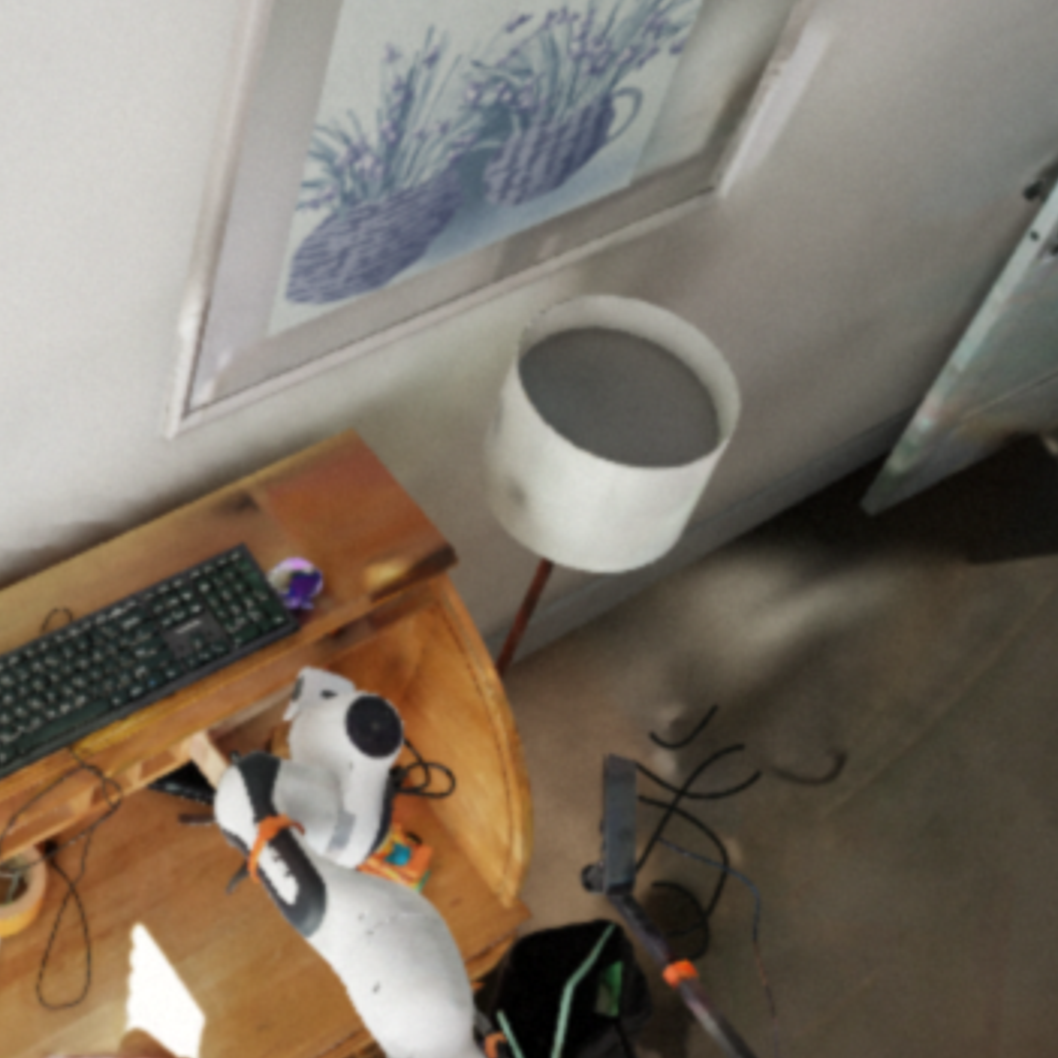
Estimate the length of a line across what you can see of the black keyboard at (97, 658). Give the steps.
True span ≈ 13.0 cm
Opposite edges: (78, 619), (127, 717)
Apparent span = sqrt((127 - 78)^2 + (717 - 619)^2) = 110 px
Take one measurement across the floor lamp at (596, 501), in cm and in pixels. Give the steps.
True span ≈ 28.8 cm
Opposite edges: (482, 444), (675, 541)
Apparent span = sqrt((675 - 482)^2 + (541 - 444)^2) = 216 px
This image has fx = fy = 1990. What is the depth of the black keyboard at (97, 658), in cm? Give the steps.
Depth = focal length * true span / apparent span = 1990 * 13.0 / 110 = 235.2 cm
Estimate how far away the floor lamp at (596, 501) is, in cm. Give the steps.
Depth = focal length * true span / apparent span = 1990 * 28.8 / 216 = 265.3 cm
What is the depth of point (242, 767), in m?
2.059
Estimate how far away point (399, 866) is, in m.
2.617
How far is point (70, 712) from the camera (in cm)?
221.8
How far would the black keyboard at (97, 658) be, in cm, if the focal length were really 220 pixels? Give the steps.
Depth = focal length * true span / apparent span = 220 * 13.0 / 110 = 26.0 cm
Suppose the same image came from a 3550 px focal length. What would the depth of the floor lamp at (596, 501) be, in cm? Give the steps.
Depth = focal length * true span / apparent span = 3550 * 28.8 / 216 = 473.3 cm
